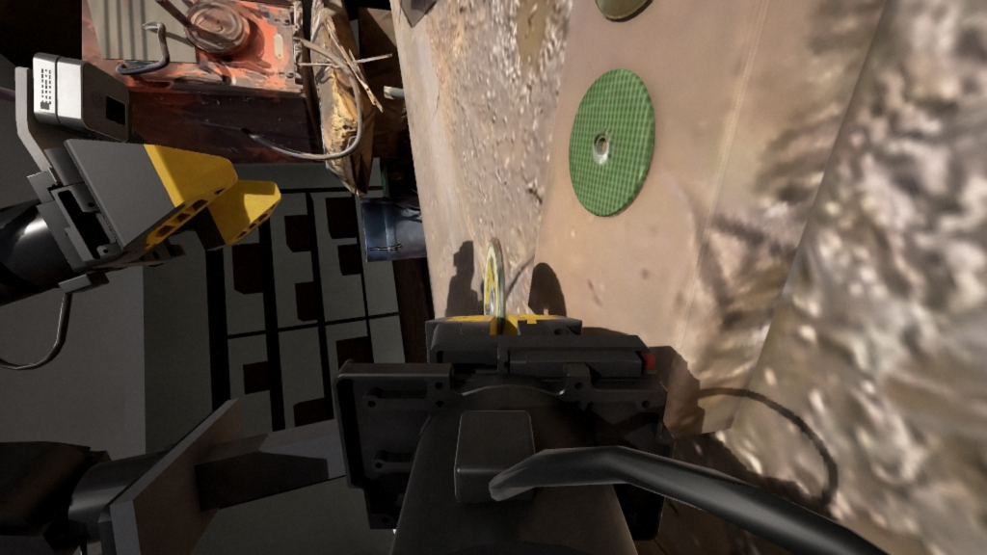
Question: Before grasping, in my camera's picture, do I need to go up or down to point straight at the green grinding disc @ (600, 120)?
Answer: up

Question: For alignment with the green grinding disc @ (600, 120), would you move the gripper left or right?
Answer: right

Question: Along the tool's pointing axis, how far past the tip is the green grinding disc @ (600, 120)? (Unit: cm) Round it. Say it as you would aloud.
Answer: three centimetres

